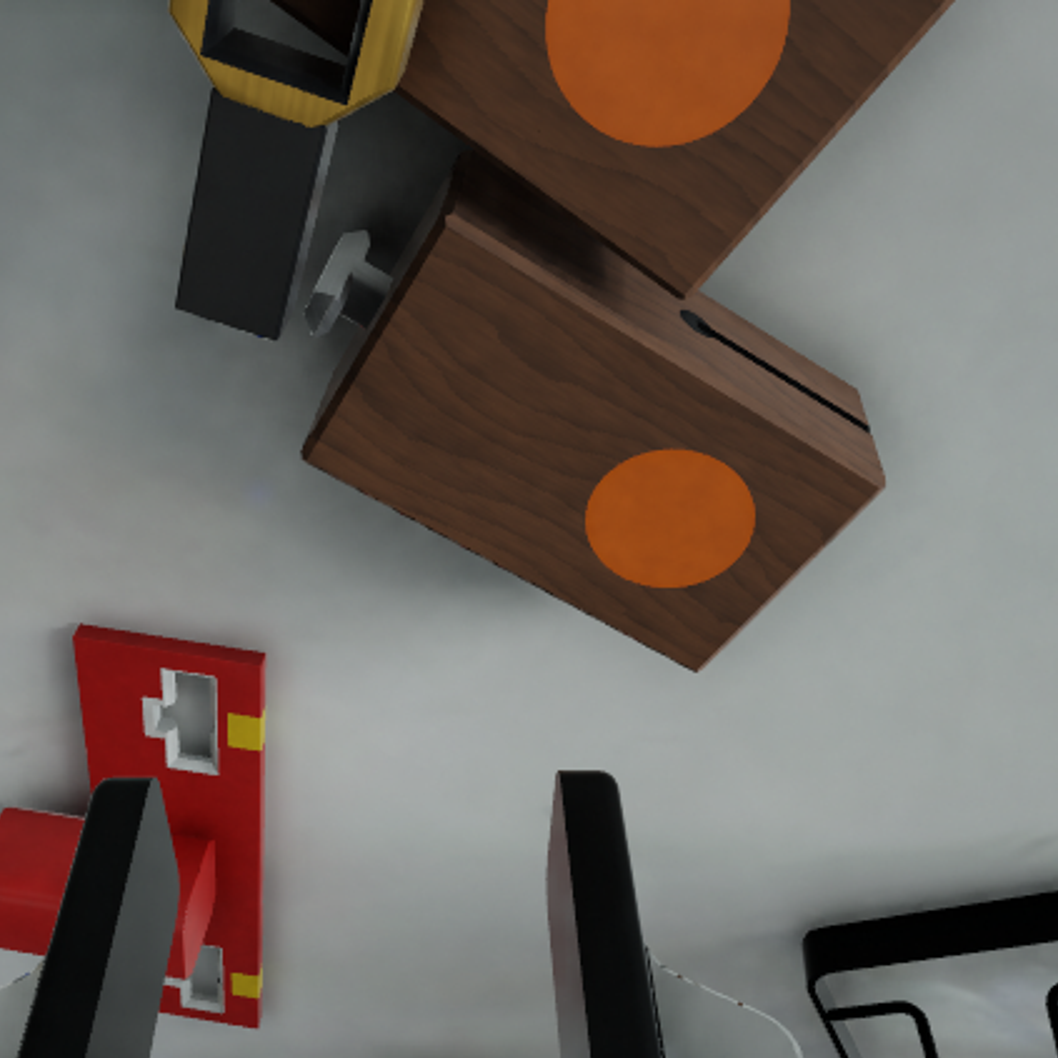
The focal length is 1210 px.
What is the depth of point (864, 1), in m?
0.151
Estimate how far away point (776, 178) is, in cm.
16.6
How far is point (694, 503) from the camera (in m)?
0.201
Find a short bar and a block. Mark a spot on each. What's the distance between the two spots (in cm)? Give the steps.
Short bar: pixel (218, 909), depth ≈ 33.1 cm
Block: pixel (671, 446), depth ≈ 19.5 cm
Gap in the image plane ≈ 14.6 cm
Depth gap = 33.1 - 19.5 = 13.6 cm
Total distance = sqrt(gap in the image plane^2 + depth gap^2) = sqrt(14.6^2 + 13.6^2) = 20.0 cm
